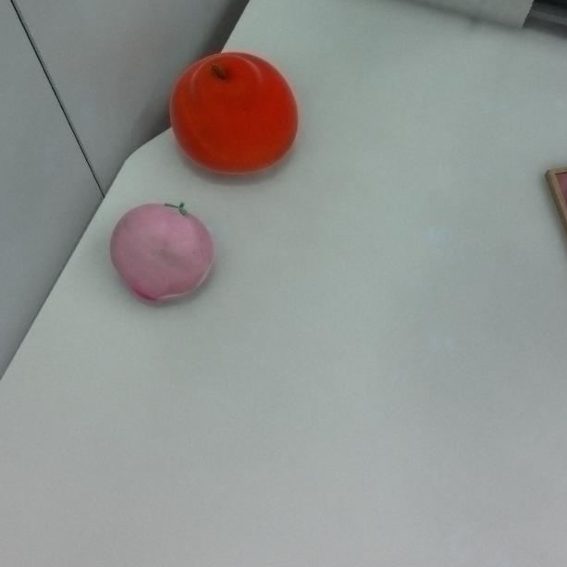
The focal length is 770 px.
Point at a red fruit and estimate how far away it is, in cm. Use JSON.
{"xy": [232, 94], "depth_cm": 49.4}
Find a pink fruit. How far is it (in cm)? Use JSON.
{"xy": [157, 266], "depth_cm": 47.8}
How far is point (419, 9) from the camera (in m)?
0.605
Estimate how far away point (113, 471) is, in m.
0.476
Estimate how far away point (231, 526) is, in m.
0.453
